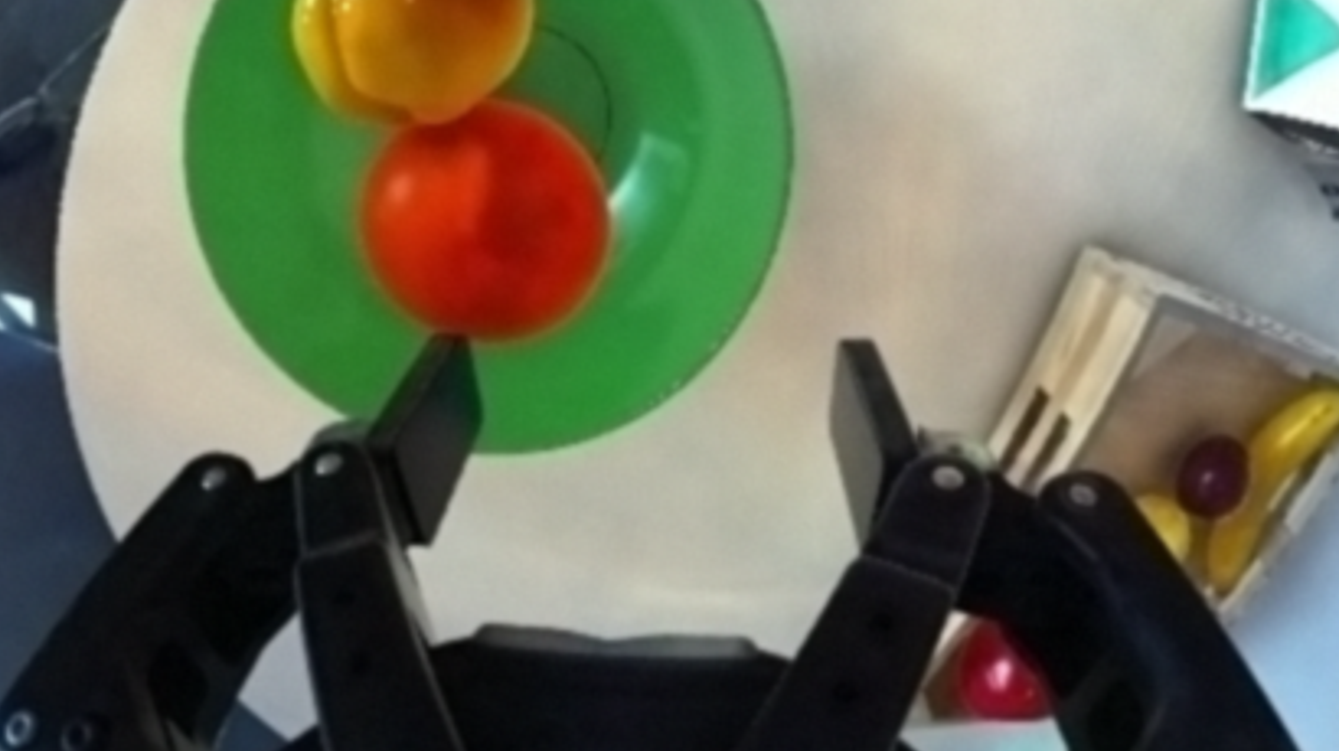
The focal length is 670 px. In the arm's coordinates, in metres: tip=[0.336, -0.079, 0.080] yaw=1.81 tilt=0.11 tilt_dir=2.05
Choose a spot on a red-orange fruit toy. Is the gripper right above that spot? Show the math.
Red-orange fruit toy: at (504, 226)
Where the gripper would land: (645, 229)
Offset right in the image ≈ -0.035 m
Offset up in the image ≈ 0.021 m
Image right, in the arm's axes = (cos(yaw), sin(yaw)) = (cos(1.81), sin(1.81)) = (-0.237, 0.972)
Image up, in the arm's axes = (-sin(yaw), cos(yaw)) = (-0.972, -0.237)
Move = offset right × image right + offset up × image up = -0.035 × (-0.237, 0.972) + 0.021 × (-0.972, -0.237) = (-0.012, -0.039) m
Target = tip + move = (0.336, -0.079) + (-0.012, -0.039) = (0.324, -0.118) m
Length of the move = √((-0.012)² + (-0.039)²) = 0.041 m
Lined up (within 0.02 m)? 0.041 ≥ 0.02, so no
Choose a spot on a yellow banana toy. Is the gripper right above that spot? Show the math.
Yellow banana toy: at (1285, 442)
Where the gripper would land: (645, 229)
Offset right in the image ≈ 0.382 m
Offset up in the image ≈ -0.139 m
Image right, in the arm's axes = (cos(yaw), sin(yaw)) = (cos(1.81), sin(1.81)) = (-0.237, 0.972)
Image up, in the arm's axes = (-sin(yaw), cos(yaw)) = (-0.972, -0.237)
Move = offset right × image right + offset up × image up = 0.382 × (-0.237, 0.972) + (-0.139) × (-0.972, -0.237) = (0.045, 0.404) m
Target = tip + move = (0.336, -0.079) + (0.045, 0.404) = (0.381, 0.325) m
Length of the move = √(0.045² + 0.404²) = 0.406 m
Lined up (within 0.02 m)? 0.406 ≥ 0.02, so no
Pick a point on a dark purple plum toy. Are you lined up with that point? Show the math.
Dark purple plum toy: at (1206, 468)
Where the gripper would land: (645, 229)
Offset right in the image ≈ 0.301 m
Offset up in the image ≈ -0.140 m
Image right, in the arm's axes = (cos(yaw), sin(yaw)) = (cos(1.81), sin(1.81)) = (-0.237, 0.972)
Image up, in the arm's axes = (-sin(yaw), cos(yaw)) = (-0.972, -0.237)
Move = offset right × image right + offset up × image up = 0.301 × (-0.237, 0.972) + (-0.140) × (-0.972, -0.237) = (0.065, 0.326) m
Target = tip + move = (0.336, -0.079) + (0.065, 0.326) = (0.401, 0.247) m
Length of the move = √(0.065² + 0.326²) = 0.332 m
Lined up (within 0.02 m)? 0.332 ≥ 0.02, so no
